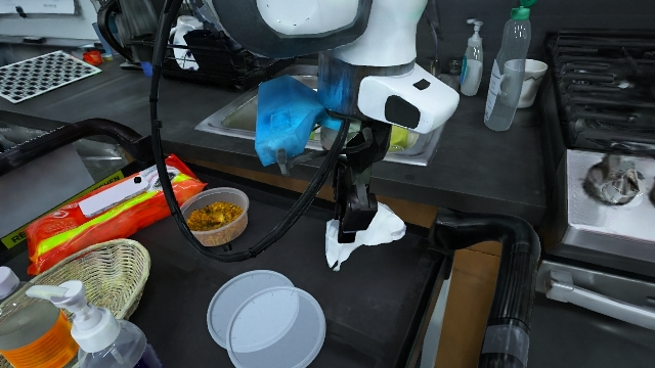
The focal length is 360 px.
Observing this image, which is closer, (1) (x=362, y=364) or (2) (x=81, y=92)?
(1) (x=362, y=364)

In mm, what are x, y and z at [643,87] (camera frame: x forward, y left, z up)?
(718, -639, 196)

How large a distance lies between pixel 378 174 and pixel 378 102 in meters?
0.343

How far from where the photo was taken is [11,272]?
350 mm

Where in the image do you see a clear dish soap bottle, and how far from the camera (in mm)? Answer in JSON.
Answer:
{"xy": [506, 98], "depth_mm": 674}

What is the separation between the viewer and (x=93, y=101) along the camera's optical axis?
1036 mm

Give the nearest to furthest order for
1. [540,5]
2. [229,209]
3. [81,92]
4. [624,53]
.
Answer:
1. [229,209]
2. [624,53]
3. [540,5]
4. [81,92]

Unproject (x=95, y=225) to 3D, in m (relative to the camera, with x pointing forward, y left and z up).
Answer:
(0.569, 0.371, -0.066)

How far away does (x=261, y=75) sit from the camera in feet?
3.356

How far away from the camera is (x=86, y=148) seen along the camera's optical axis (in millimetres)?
953

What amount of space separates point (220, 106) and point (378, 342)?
735 millimetres

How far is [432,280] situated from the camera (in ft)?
1.530

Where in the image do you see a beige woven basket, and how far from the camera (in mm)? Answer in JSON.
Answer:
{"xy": [116, 276], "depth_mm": 511}

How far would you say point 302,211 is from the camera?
25.1 centimetres

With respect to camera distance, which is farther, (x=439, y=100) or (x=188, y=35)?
(x=188, y=35)

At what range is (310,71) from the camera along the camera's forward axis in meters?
1.117

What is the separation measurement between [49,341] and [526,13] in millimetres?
825

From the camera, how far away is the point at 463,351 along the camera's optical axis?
0.852 m

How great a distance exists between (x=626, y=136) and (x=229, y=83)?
2.892 ft

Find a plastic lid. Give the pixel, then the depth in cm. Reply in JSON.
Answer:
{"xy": [282, 334], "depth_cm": 42.1}
